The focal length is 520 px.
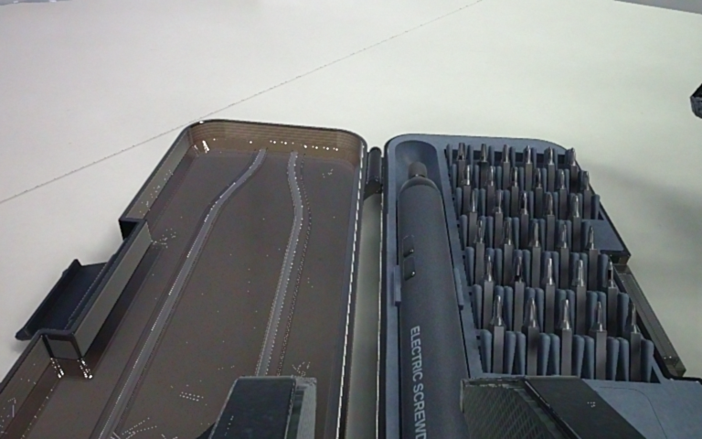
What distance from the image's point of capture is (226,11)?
17.95 inches

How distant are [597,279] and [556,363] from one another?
42 millimetres

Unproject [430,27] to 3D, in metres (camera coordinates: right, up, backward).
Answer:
(0.064, 0.156, -0.427)

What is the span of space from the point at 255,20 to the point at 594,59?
26.5cm

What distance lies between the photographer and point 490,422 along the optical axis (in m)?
0.07

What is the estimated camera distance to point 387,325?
5.60 inches

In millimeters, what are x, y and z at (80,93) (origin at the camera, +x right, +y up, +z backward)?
(-158, 73, -306)

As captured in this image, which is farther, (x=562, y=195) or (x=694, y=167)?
(x=694, y=167)

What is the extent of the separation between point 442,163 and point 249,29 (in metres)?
0.27

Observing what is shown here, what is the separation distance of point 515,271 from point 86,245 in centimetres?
15.1

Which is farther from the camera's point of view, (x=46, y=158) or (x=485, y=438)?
(x=46, y=158)

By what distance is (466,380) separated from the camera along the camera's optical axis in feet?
0.30

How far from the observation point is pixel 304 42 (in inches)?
15.37

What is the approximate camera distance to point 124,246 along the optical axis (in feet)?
0.53

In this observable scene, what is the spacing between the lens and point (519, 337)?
0.434ft

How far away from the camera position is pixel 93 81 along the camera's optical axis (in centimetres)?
32.1

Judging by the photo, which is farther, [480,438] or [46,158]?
[46,158]
